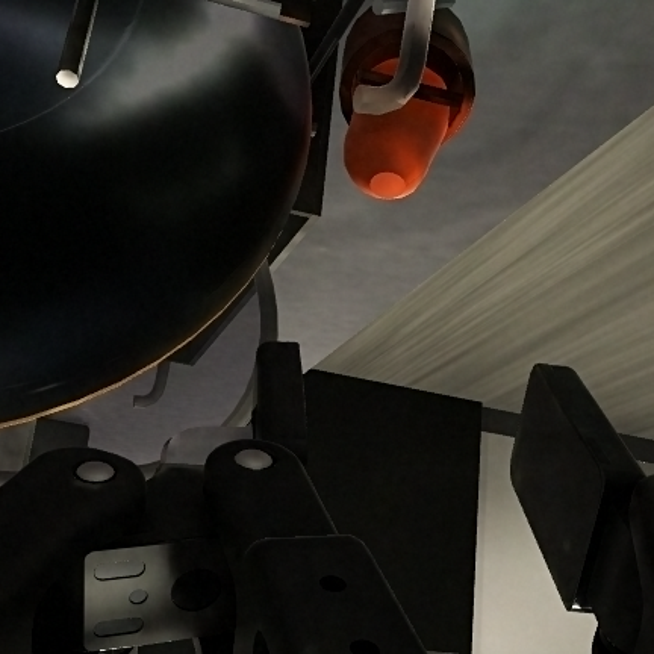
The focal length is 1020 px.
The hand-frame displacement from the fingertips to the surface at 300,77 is 1.4 centimeters left, 3.5 centimeters up and 11.3 centimeters forward.
